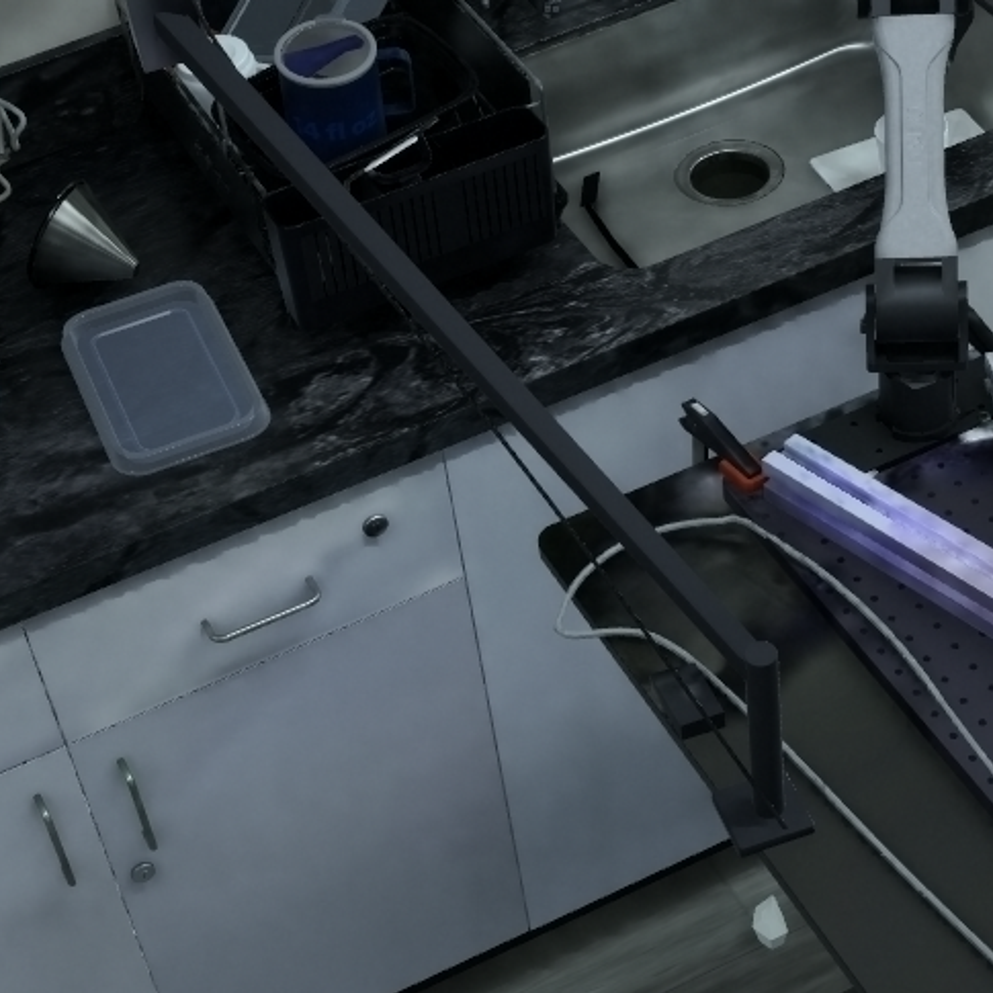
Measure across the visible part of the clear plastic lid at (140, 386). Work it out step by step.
True size ≈ 14.4 cm
Edge pixels: (88, 409), (235, 345)
Size in pixels = √((235 - 88)² + (409 - 345)²) = 160 px
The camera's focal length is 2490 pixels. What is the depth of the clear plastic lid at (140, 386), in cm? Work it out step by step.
Distance from the camera = focal length × true size / size in pixels = 2490 × 14.4 / 160 = 224.1 cm
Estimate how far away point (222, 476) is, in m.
2.162
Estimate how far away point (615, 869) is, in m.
2.727
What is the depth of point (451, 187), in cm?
218.1
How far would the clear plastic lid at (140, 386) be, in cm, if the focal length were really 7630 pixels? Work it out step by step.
Distance from the camera = focal length × true size / size in pixels = 7630 × 14.4 / 160 = 686.7 cm
